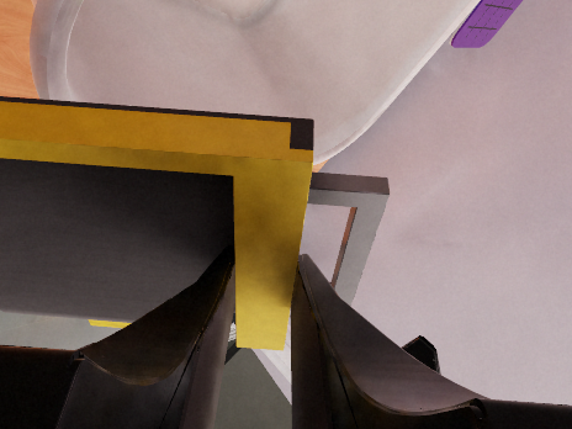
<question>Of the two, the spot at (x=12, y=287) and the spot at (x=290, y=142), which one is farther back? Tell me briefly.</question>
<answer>It would be the spot at (x=12, y=287).</answer>
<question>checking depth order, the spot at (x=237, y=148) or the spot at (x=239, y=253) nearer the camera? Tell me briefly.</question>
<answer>The spot at (x=237, y=148) is nearer.</answer>
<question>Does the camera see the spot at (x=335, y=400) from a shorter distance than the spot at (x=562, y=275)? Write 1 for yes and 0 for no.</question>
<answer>1</answer>
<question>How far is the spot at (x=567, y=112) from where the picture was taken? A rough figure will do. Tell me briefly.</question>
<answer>I'd say 31 inches.</answer>
